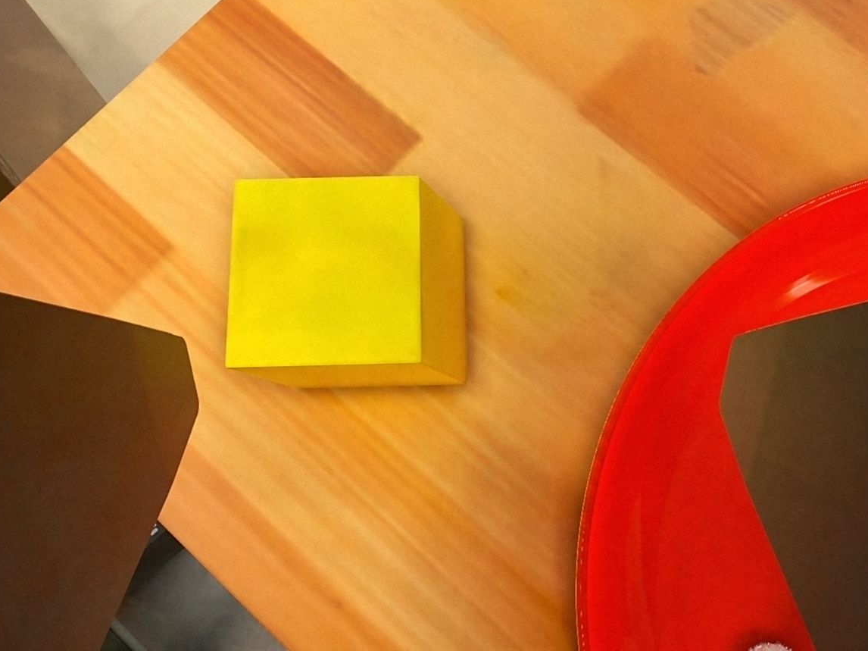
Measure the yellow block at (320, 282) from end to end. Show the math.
Real span: about 5.3 cm
Edges: (229, 284), (465, 279)
Apparent span = sqrt((465 - 229)^2 + (284 - 279)^2) = 236 px
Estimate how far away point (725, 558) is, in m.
0.189
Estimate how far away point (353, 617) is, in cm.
18.9
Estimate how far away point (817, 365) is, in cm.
8.4
